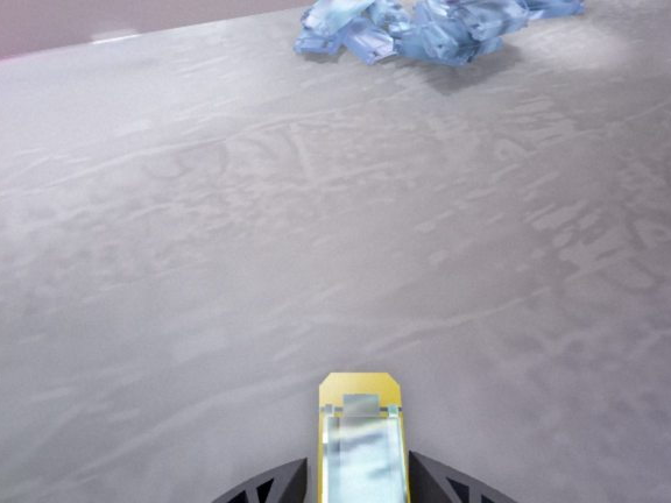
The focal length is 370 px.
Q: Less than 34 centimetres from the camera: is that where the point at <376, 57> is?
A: yes
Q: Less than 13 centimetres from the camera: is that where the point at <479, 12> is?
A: no
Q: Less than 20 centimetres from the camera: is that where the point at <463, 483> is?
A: yes
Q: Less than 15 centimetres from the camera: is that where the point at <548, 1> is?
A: no
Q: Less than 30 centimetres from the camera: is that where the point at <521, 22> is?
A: yes
